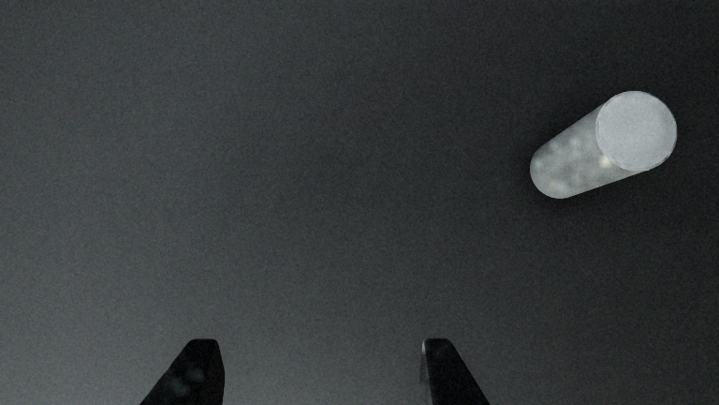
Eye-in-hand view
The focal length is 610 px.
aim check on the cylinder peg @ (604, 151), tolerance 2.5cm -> No.
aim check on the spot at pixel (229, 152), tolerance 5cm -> Yes.
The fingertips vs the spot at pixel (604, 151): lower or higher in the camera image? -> In the camera image, the fingertips appear lower than the spot at pixel (604, 151).
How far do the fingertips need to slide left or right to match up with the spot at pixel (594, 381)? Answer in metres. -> Just about 0.069m to the right.
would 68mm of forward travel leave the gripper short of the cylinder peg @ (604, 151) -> No.
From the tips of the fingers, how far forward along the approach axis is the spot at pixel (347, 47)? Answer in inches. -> The spot at pixel (347, 47): 4.0in.
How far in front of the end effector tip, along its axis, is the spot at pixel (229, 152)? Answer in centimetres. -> 8.0cm in the pointing direction.
